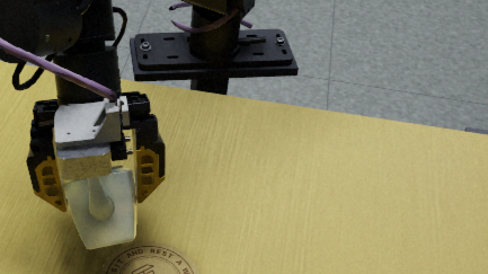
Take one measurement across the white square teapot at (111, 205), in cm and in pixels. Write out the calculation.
Actual size: about 5.9 cm
Opposite edges: (71, 214), (136, 201)
Size in the image = sqrt((136 - 71)^2 + (214 - 201)^2) = 66 px
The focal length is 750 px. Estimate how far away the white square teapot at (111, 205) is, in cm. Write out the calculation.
Distance = focal length * actual size / size in the image = 750 * 5.9 / 66 = 67.0 cm
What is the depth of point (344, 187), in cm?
80.6
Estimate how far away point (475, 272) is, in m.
0.725
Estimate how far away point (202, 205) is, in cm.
78.4
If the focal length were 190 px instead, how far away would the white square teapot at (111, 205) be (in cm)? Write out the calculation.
Distance = focal length * actual size / size in the image = 190 * 5.9 / 66 = 17.0 cm
